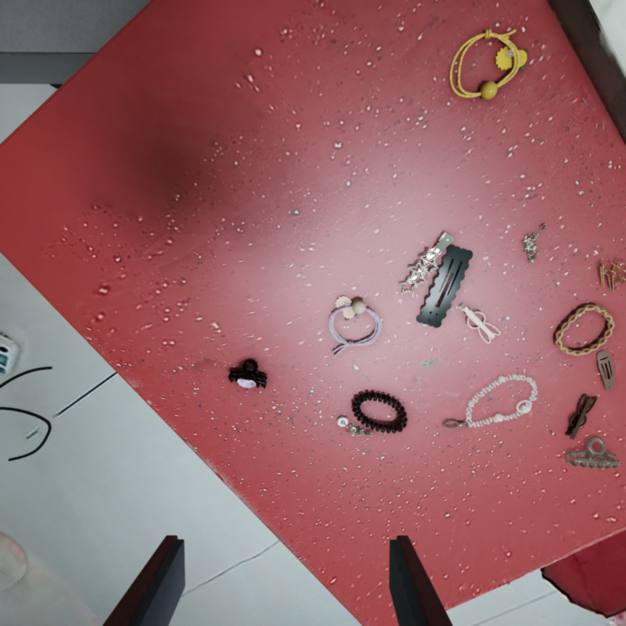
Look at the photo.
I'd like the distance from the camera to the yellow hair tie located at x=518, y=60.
Approx. 314 millimetres.
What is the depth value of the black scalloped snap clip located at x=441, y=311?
Approx. 388 millimetres.
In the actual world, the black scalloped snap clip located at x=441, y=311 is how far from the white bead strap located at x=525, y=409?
Approx. 158 millimetres.
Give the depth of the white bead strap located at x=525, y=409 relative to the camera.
Approx. 424 millimetres.
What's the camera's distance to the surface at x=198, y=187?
Approx. 354 millimetres.
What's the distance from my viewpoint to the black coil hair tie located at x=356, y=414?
Approx. 423 millimetres.
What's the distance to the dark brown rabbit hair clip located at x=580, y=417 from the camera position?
Approx. 428 millimetres.
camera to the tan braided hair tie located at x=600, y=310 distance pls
Approx. 385 millimetres.
